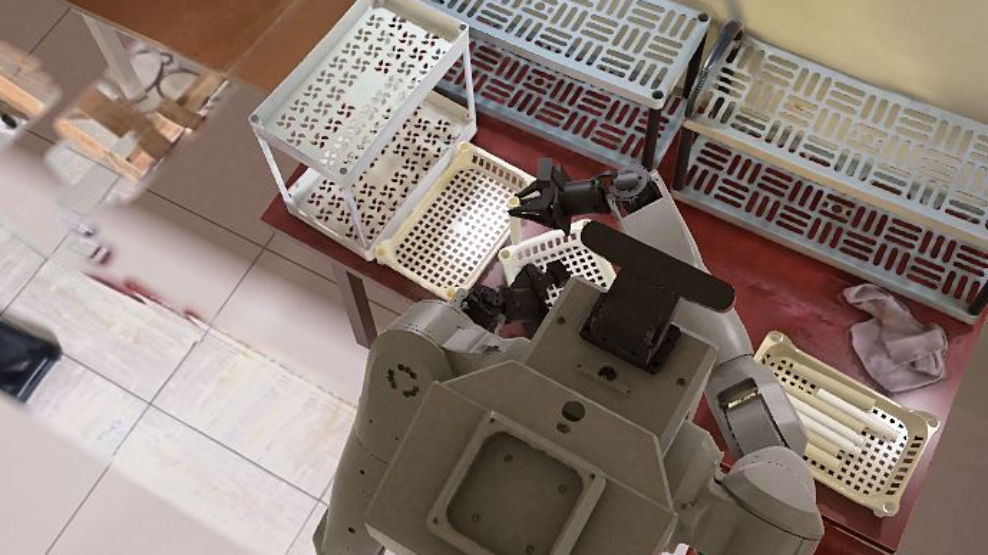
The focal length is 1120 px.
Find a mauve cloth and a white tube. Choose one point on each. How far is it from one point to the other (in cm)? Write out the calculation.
Mauve cloth: pixel (886, 350), depth ≈ 193.5 cm
White tube: pixel (820, 420), depth ≈ 186.6 cm
Offset across the image ≈ 17.6 cm
Depth offset = 193.5 - 186.6 = 6.9 cm
Straight-line distance = √(offset across the image² + depth offset²) = √(17.6² + 6.9²) = 18.9 cm
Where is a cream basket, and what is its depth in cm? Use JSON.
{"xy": [390, 248], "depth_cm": 210.5}
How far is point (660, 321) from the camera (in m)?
1.174
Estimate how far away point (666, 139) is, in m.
2.119
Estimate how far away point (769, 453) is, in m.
1.433
